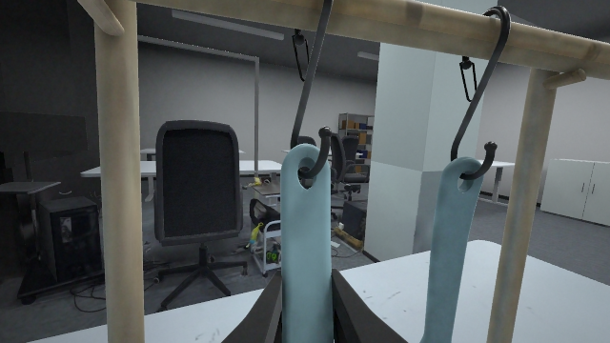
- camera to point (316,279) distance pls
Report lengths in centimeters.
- Depth: 9 centimeters.
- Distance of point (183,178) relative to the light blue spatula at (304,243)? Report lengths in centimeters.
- 144 centimeters
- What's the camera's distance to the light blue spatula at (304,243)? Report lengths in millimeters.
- Depth: 95 millimeters.
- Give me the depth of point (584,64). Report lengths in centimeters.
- 14 centimeters, roughly.
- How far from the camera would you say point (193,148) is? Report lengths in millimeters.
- About 1296 millimeters.
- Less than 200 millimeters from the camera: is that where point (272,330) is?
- yes
